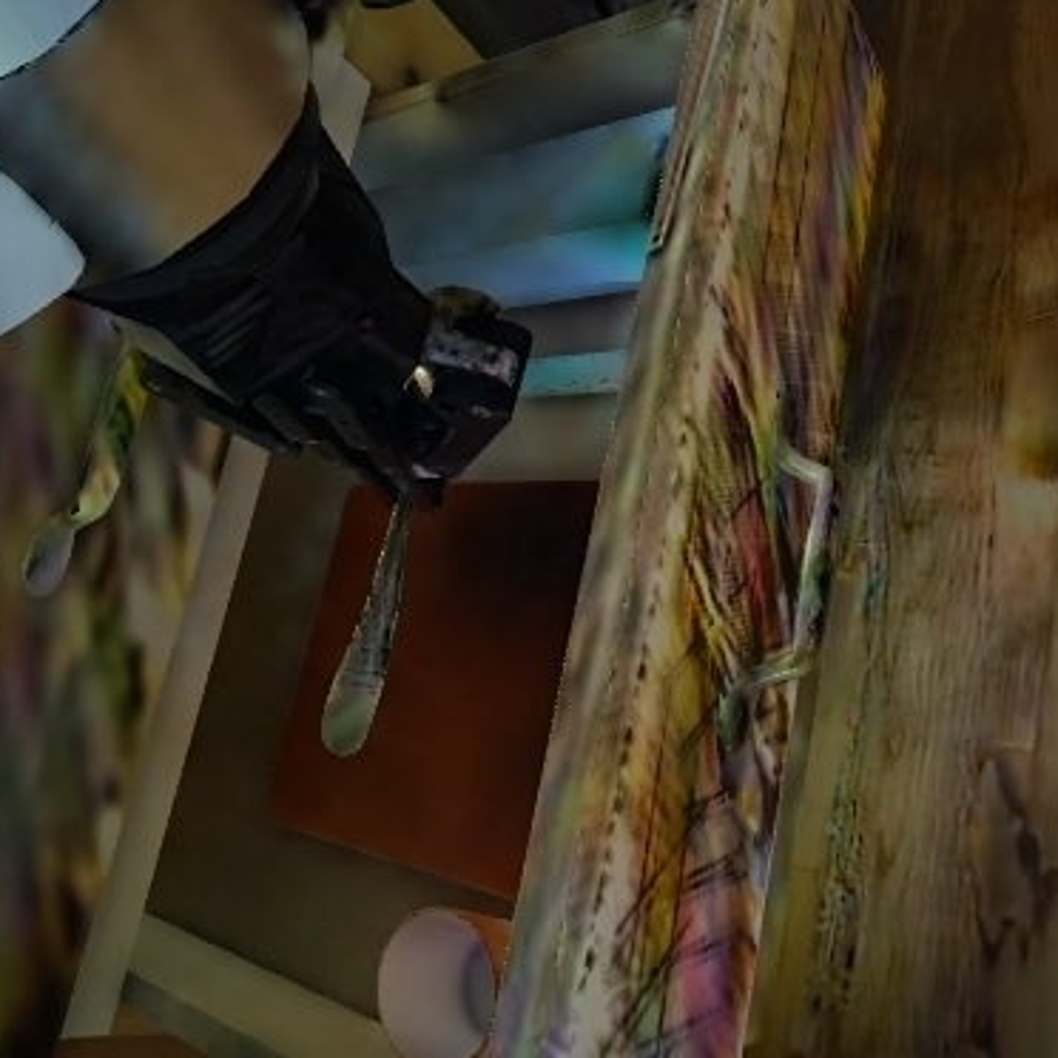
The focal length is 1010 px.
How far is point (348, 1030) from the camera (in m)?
0.407
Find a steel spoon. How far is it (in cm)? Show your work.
Location: (359, 678)
Opposite edges: (335, 753), (406, 539)
Span in pixels = √((406 − 335)² + (753 − 539)²) = 225 px
Actual span ≈ 8.0 cm
Depth = focal length × actual span / span in pixels = 1010 × 8.0 / 225 = 35.9 cm
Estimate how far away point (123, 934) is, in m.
0.416
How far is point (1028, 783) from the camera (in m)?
0.828
